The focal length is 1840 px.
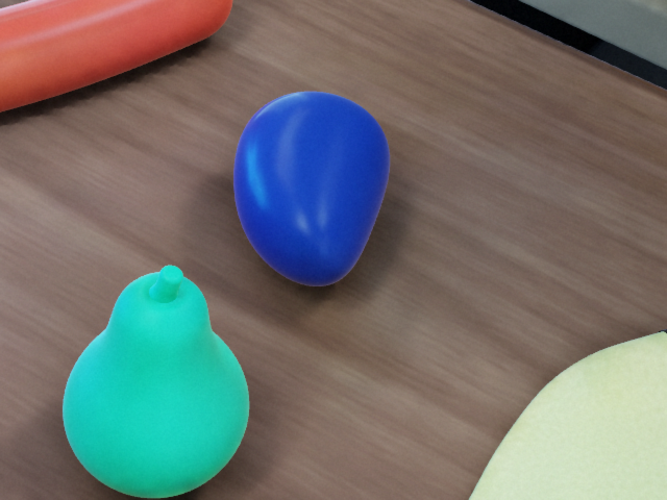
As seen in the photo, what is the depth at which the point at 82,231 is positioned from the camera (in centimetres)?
47.5

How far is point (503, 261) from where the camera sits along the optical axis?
481 mm

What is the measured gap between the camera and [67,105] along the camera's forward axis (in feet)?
1.67

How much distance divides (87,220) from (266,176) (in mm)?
56

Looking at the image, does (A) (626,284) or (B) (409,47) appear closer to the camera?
(A) (626,284)

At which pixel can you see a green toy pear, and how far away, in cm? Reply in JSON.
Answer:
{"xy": [165, 428], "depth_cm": 39.5}

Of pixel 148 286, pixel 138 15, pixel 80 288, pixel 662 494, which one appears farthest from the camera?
pixel 138 15

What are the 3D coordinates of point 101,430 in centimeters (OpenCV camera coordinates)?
(-5.0, 3.9, 39.7)

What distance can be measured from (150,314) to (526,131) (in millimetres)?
167

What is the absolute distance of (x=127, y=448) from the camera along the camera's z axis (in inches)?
15.59

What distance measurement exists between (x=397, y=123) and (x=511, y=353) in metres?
0.09

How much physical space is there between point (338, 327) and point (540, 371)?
5.1cm

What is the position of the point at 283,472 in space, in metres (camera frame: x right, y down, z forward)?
(-0.011, 0.052, 0.427)

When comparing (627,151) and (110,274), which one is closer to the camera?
(110,274)

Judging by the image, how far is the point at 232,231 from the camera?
48.0 cm

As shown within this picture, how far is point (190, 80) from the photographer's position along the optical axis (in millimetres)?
521

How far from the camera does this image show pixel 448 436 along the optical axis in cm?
43.8

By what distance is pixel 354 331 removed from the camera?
0.46 meters
